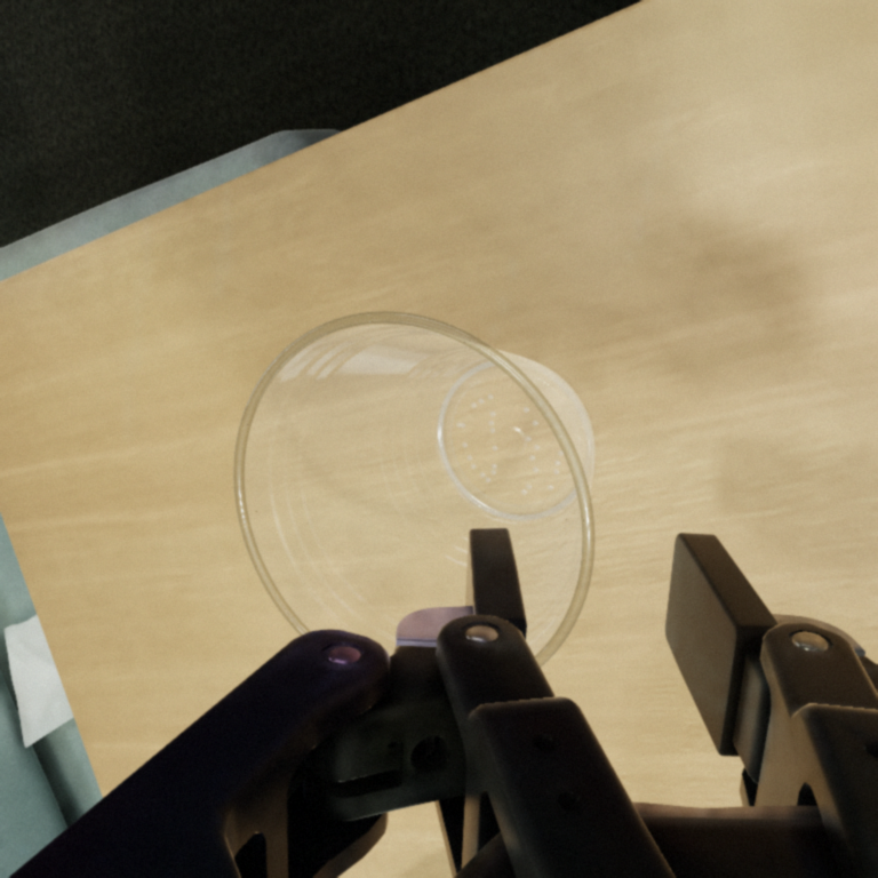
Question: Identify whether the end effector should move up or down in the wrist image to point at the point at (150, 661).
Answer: Down

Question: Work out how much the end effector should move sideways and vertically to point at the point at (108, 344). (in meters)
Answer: Left: 0.151 m, up: 0.003 m

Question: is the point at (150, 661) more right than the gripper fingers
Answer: No

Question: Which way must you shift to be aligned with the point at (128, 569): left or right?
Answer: Left

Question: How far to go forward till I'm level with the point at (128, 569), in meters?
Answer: 0.187 m

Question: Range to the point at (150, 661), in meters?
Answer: 0.384 m

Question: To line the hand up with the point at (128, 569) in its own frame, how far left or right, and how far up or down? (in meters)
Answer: Left: 0.152 m, down: 0.089 m

